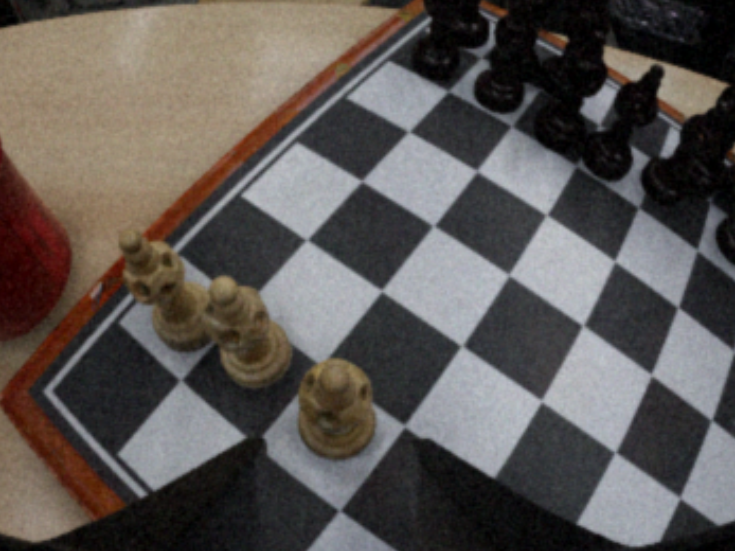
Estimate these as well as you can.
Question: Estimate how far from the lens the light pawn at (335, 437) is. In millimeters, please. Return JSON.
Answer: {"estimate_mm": 164}

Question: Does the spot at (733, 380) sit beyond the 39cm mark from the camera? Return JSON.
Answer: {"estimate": false}

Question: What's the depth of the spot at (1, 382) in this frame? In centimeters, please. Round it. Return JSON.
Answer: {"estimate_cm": 20}

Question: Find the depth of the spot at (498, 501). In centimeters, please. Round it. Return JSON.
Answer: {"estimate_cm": 7}

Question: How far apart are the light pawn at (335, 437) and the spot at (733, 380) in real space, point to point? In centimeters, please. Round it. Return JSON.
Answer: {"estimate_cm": 19}

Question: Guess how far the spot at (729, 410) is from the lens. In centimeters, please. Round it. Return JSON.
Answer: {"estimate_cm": 18}

